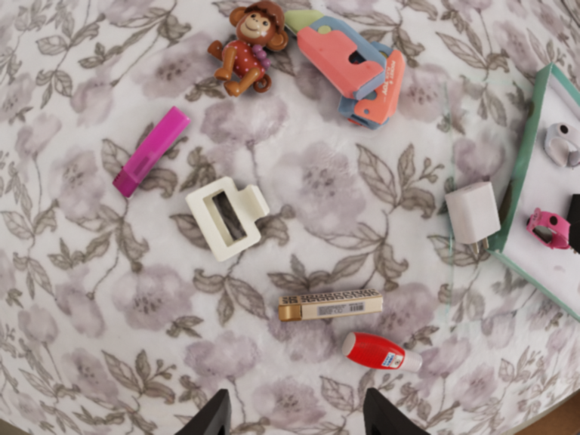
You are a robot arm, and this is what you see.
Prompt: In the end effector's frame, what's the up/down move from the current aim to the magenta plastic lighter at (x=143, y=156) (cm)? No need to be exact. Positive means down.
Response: -9

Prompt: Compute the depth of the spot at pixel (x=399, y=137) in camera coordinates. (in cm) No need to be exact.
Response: 23

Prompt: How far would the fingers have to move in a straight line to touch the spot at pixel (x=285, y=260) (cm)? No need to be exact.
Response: 13

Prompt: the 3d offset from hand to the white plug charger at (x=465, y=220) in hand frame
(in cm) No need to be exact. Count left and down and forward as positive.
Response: -14, -4, +12

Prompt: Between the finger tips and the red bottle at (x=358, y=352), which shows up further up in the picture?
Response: The red bottle at (x=358, y=352)

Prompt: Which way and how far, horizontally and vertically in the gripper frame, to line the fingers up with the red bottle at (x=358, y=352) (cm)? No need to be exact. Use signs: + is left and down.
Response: -5, +6

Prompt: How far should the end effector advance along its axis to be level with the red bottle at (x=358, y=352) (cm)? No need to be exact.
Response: 10

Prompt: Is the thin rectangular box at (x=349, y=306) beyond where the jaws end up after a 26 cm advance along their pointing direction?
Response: No

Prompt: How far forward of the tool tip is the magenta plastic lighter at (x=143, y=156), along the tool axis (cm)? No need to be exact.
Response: 13

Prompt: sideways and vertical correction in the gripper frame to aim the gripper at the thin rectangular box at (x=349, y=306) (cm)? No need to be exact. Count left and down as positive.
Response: -4, +2

